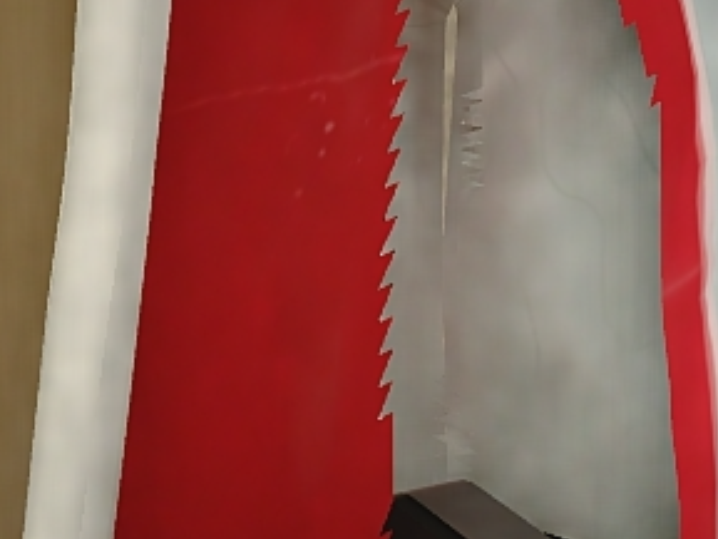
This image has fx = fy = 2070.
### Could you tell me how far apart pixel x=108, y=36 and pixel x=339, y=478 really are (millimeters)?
Looks like 41mm.

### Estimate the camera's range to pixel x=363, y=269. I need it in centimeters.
11.5cm from the camera.

